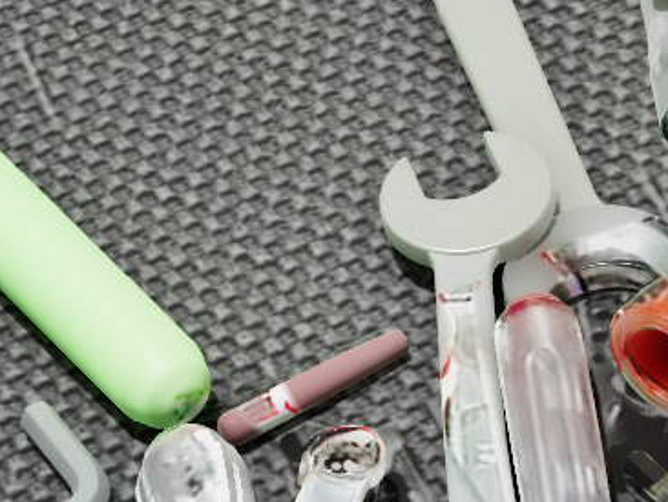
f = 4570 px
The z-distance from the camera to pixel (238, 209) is 83.7 cm.
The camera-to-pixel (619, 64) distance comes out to 85.4 cm.
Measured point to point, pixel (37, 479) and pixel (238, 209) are 7.4 cm apart.
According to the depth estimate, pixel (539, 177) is 81.4 cm from the camera.
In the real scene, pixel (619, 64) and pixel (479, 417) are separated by 10.6 cm, point to point.
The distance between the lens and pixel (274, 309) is 81.6 cm.
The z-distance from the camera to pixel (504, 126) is 83.5 cm.
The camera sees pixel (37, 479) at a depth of 79.1 cm.
